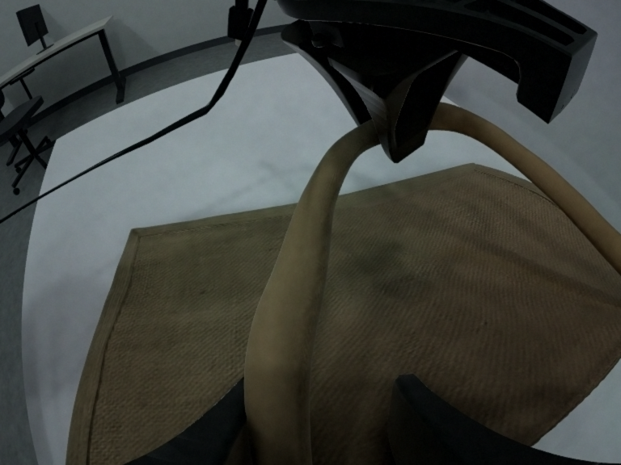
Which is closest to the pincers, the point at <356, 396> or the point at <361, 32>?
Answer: The point at <356, 396>
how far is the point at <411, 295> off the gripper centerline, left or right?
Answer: 51 millimeters right
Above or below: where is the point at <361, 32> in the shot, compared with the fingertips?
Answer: Above
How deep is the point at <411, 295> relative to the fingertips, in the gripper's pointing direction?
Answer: 82 millimeters
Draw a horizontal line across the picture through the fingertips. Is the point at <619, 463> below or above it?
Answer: Below
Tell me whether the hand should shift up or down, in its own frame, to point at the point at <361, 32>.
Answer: Up
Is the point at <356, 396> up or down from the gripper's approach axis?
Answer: Down
